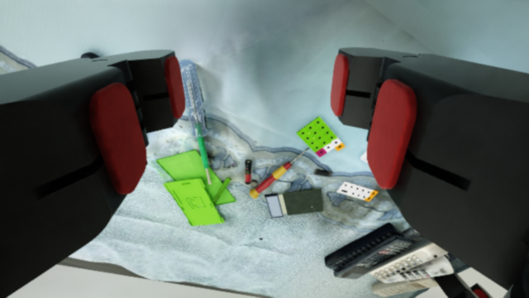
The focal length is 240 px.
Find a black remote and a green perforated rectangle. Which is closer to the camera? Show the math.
Black remote: pixel (333, 263), depth: about 48.9 cm
Green perforated rectangle: pixel (322, 139), depth: about 33.2 cm
Comparison: 33.2 < 48.9
Answer: green perforated rectangle
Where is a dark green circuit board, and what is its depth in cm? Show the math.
Location: (315, 204)
Opposite edges: (267, 206), (322, 200)
Size in the image = sqrt((322 - 267)^2 + (206 - 200)^2) = 55 px
Physical size: about 9.3 cm
Depth = focal length * physical size / size in the image = 240 * 9.3 / 55 = 40.6 cm
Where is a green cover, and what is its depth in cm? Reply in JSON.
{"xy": [190, 189], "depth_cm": 38.2}
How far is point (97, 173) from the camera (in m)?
0.07
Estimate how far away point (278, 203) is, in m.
0.41
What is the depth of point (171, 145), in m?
0.34
